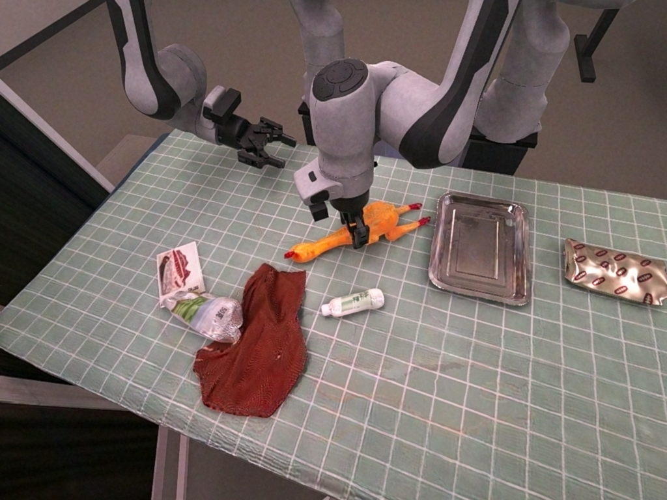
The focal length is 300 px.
Seen from the camera, the foil package seen at column 606, row 273 lies at a depth of 543 mm.
The scene depth at the tray seen at column 488, row 258 is 617 mm.
As far as I can tell, the crumpled plastic bag seen at column 210, row 312 is 547 mm from the camera.
Measured from the camera, the white bottle seen at column 343, row 303 is 557 mm away.
Going straight from the white bottle seen at column 343, row 303 to the crumpled plastic bag seen at column 210, row 312 covers 244 mm.
From the foil package seen at column 606, row 273 to the orange rubber chicken seen at column 387, row 219 it is 406 mm.
